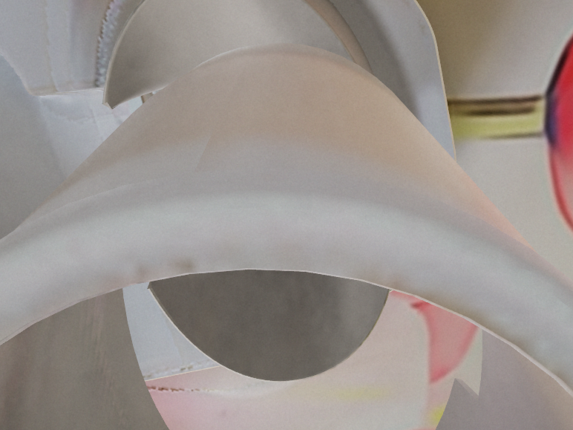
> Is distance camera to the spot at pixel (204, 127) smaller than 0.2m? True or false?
true
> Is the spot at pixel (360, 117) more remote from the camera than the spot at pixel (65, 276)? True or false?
true
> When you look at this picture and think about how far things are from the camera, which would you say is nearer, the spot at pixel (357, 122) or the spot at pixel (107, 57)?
spot at pixel (357, 122)
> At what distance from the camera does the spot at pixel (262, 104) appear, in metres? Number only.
0.092
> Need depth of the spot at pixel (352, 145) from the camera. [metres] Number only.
0.075
